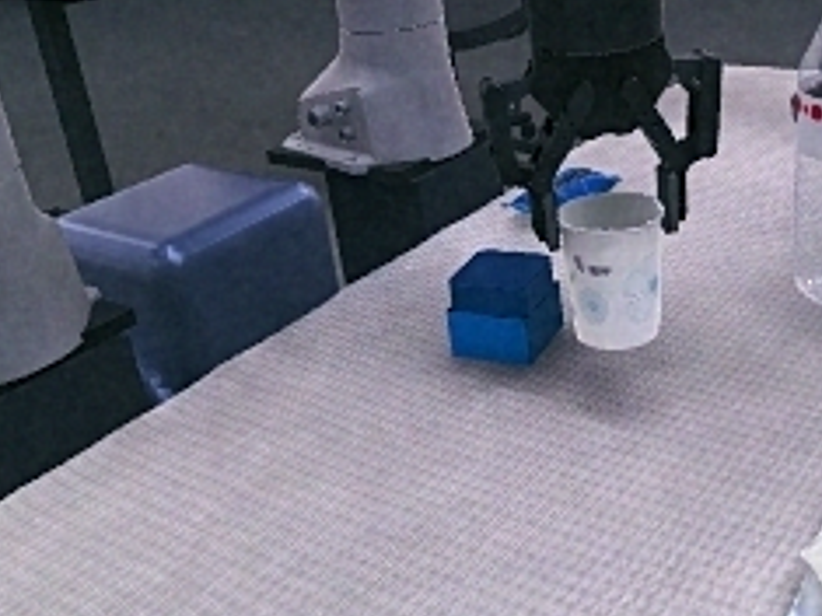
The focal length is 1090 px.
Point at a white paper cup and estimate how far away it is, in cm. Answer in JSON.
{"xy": [624, 306], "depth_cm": 64.1}
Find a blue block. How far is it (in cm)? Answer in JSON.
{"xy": [515, 323], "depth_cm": 74.7}
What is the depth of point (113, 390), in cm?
87.1
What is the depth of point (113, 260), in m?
0.988
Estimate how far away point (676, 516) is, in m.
0.597
